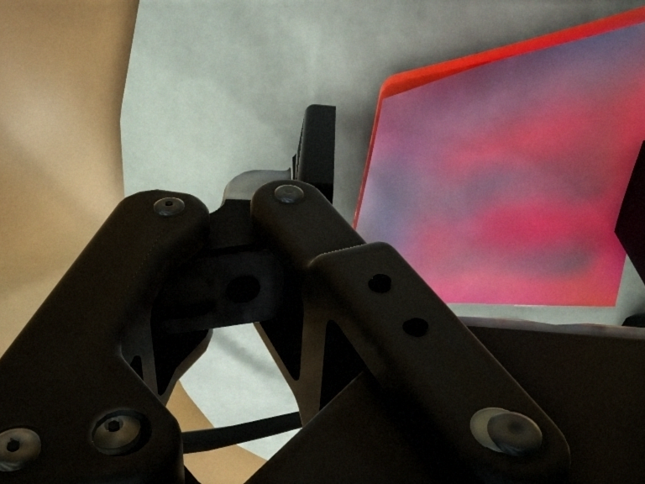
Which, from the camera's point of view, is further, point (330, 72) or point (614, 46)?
point (330, 72)

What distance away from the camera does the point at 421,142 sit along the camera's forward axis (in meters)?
0.151

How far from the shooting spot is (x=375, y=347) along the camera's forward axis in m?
0.084

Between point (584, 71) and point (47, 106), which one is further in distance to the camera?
point (47, 106)

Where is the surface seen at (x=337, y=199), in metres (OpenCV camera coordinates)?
(0.004, -0.011, 0.183)

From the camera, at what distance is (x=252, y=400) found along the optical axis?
0.225 m

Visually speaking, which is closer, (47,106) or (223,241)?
(223,241)

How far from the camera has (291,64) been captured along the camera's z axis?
0.168 metres

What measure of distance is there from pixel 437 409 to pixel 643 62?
0.097 meters

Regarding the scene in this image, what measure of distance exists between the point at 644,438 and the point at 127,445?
2.23 inches

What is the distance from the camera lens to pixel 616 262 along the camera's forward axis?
163 mm

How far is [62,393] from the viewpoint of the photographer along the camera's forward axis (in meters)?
0.079

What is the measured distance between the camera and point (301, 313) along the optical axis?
0.411ft

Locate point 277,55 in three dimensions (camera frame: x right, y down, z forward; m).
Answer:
(-0.010, -0.042, 0.167)

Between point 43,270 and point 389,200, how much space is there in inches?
4.48

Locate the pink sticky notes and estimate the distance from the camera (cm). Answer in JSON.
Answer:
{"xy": [524, 201], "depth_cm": 16.0}

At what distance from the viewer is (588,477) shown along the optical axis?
77 millimetres

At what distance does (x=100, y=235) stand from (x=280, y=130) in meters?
0.078
